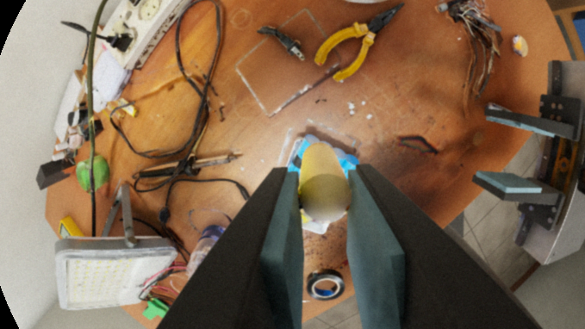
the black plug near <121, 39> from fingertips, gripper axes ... Left by 255 mm, up by 141 mm and forward by 178 mm
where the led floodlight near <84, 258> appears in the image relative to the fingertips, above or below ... Below
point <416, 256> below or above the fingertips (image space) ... Below
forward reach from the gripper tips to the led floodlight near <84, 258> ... 81 mm
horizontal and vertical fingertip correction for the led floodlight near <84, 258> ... Left by 300 mm and down by 128 mm
